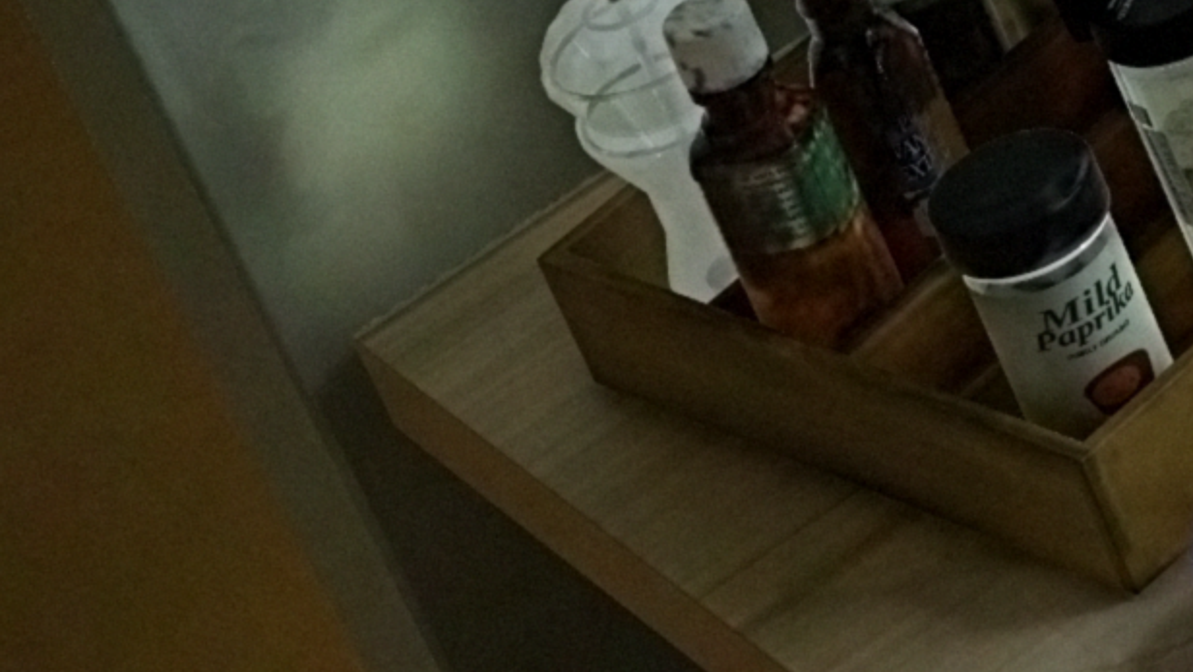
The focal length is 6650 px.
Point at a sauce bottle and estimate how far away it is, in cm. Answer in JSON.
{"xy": [808, 181], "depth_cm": 199.9}
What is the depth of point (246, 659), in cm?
377.6
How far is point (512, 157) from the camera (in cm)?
222.8
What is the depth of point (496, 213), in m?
2.231
